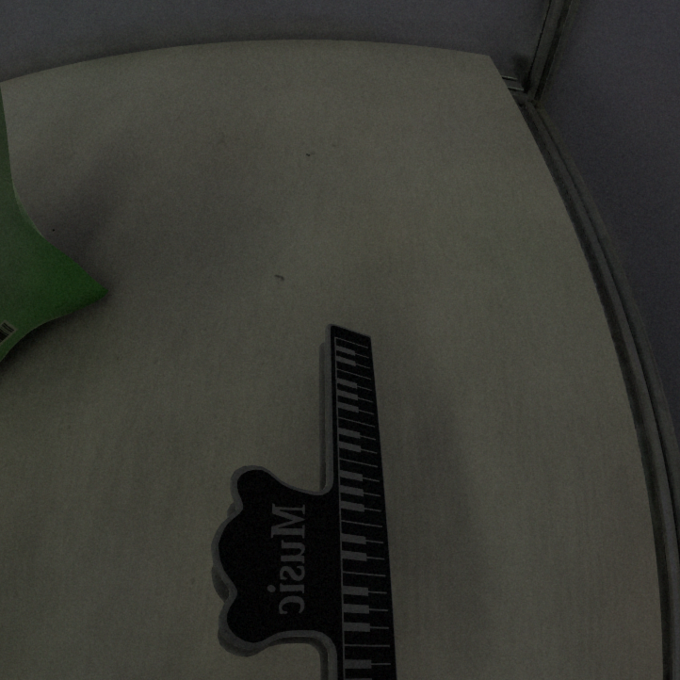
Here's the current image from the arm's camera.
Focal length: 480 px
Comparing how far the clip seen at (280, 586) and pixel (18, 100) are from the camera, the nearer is the clip seen at (280, 586).
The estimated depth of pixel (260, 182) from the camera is 334mm.
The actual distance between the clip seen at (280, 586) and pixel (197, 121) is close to 403mm.
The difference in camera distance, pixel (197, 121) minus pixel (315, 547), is 285mm.
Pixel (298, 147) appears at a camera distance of 360mm.
